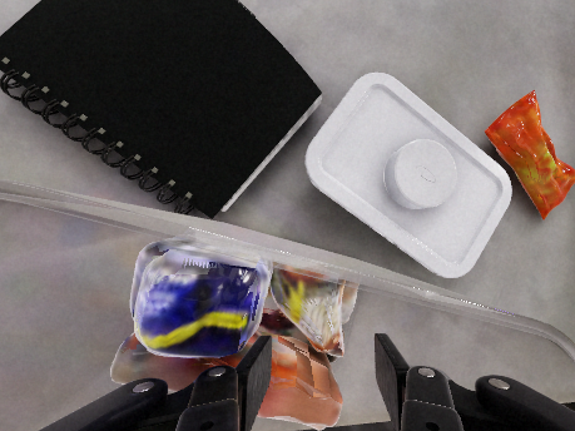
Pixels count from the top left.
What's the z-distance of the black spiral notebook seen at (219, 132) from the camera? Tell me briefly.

I'd say 7.1 in.

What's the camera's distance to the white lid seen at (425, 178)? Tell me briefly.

About 6.0 in.

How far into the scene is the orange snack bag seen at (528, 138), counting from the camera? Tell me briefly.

It's roughly 6.8 in from the lens.

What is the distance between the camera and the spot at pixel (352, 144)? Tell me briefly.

Estimated at 6.6 in.

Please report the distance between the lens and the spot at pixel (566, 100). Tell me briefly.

Around 7.9 in.

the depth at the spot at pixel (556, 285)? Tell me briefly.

Around 7.7 in.

